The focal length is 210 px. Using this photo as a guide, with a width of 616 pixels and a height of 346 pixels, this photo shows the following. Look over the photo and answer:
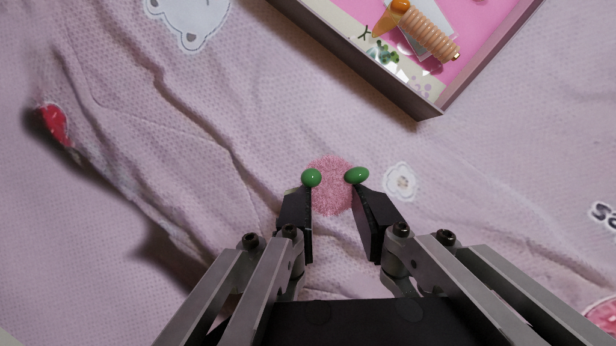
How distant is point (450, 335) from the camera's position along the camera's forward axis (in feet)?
0.135

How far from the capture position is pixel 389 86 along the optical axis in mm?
190

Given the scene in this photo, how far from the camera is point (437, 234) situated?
67 mm

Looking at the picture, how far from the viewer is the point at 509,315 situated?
39 millimetres

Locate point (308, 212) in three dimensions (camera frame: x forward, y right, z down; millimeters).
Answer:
(89, 0, 17)

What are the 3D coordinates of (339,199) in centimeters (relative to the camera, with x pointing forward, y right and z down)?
(11.8, 1.8, 1.5)

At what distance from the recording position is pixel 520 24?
0.172 meters

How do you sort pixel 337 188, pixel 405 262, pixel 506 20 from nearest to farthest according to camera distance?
1. pixel 405 262
2. pixel 337 188
3. pixel 506 20

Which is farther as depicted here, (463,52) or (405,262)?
(463,52)

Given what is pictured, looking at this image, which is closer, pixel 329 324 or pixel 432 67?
pixel 329 324

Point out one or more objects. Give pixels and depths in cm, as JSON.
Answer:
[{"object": "shallow open box", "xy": [346, 47], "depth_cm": 17.9}, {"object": "pink pompom hair clip", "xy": [328, 179], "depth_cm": 11.6}, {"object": "orange ribbed hair clip", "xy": [399, 13], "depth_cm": 18.9}]

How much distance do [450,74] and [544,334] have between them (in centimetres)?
22.9

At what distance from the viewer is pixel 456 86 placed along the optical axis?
0.622 feet

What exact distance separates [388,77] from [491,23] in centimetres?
13.0

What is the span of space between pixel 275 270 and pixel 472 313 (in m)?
0.042

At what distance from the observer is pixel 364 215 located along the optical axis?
9.1 centimetres

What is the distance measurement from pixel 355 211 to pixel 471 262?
0.058 meters

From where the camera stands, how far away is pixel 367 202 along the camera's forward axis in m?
0.095
